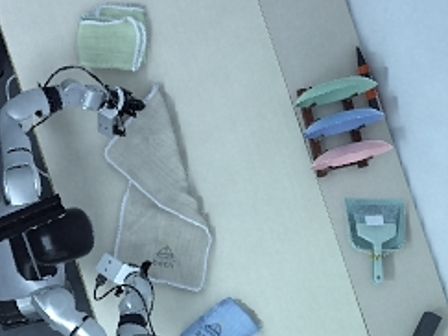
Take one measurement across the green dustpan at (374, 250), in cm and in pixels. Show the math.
Real size ≈ 21.3 cm
Edges: (374, 197), (374, 284)
Size in pixels = 284 − 197 = 87 px
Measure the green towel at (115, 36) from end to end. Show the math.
Real size ≈ 17.0 cm
Edges: (76, 34), (147, 39)
Size in pixels = √((147 − 76)² + (39 − 34)²) = 71 px
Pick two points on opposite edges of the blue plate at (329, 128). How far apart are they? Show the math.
Real size ≈ 17.2 cm
Edges: (306, 130), (379, 112)
Size in pixels = √((379 − 306)² + (130 − 112)²) = 75 px
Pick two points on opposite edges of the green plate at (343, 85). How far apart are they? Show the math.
Real size ≈ 17.7 cm
Edges: (297, 100), (372, 81)
Size in pixels = √((372 − 297)² + (100 − 81)²) = 77 px
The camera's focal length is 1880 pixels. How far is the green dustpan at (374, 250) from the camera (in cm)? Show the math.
Depth = focal length × real size / size in pixels = 1880 × 21.3 / 87 = 460.3 cm
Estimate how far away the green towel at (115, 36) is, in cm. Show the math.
Depth = focal length × real size / size in pixels = 1880 × 17.0 / 71 = 450.1 cm
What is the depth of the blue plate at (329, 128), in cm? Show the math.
Depth = focal length × real size / size in pixels = 1880 × 17.2 / 75 = 431.1 cm
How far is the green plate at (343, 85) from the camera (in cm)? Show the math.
Depth = focal length × real size / size in pixels = 1880 × 17.7 / 77 = 432.2 cm
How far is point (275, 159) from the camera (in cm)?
447.5
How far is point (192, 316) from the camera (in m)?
4.43
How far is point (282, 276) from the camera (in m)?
4.46
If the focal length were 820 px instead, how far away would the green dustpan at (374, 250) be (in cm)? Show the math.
Depth = focal length × real size / size in pixels = 820 × 21.3 / 87 = 200.8 cm
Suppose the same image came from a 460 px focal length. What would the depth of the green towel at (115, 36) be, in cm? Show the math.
Depth = focal length × real size / size in pixels = 460 × 17.0 / 71 = 110.1 cm
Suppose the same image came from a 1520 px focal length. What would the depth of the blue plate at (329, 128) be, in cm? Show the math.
Depth = focal length × real size / size in pixels = 1520 × 17.2 / 75 = 348.6 cm
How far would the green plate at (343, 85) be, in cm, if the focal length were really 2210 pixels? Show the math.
Depth = focal length × real size / size in pixels = 2210 × 17.7 / 77 = 508.0 cm
